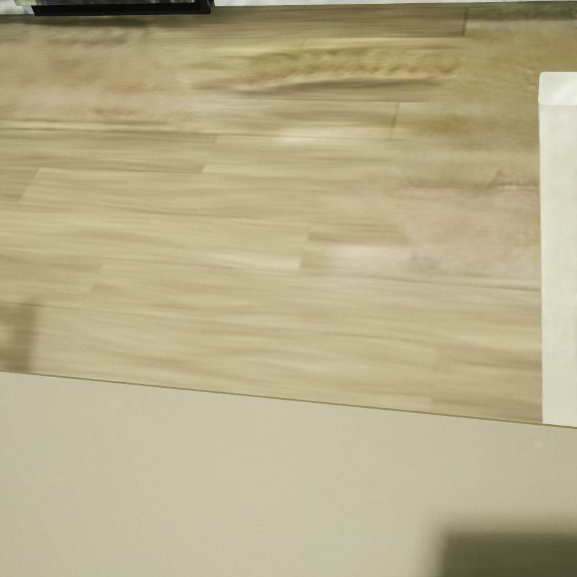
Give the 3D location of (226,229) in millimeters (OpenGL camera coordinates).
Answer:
(-142, 135, -1770)

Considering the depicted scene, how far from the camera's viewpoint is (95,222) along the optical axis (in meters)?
1.855

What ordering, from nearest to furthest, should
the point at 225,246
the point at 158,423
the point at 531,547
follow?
1. the point at 531,547
2. the point at 158,423
3. the point at 225,246

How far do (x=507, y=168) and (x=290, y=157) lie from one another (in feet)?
1.709

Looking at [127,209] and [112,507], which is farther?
[127,209]

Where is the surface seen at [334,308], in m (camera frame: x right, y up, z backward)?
(0.094, -0.040, -1.568)

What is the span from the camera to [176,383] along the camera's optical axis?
4.932ft

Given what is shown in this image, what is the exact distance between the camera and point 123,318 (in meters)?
1.637

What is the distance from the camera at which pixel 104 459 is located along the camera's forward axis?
0.343 metres

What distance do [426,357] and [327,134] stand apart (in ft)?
2.400

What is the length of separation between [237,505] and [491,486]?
4.09 inches

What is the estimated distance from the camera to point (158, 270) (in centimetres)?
171.6

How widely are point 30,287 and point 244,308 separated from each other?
20.18 inches

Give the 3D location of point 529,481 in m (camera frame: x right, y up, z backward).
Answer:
(0.096, -0.077, -0.306)

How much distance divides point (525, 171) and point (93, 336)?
3.364 feet

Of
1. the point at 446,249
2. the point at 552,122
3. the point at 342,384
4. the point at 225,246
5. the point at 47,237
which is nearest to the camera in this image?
the point at 552,122

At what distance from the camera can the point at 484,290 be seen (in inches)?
60.58

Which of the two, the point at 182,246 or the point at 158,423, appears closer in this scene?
the point at 158,423

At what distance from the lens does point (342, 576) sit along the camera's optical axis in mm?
292

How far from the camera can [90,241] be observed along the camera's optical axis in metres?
1.815

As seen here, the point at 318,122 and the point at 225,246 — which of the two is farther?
the point at 318,122

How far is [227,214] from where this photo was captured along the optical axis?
180.5 centimetres

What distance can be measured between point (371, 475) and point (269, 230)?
1445 mm
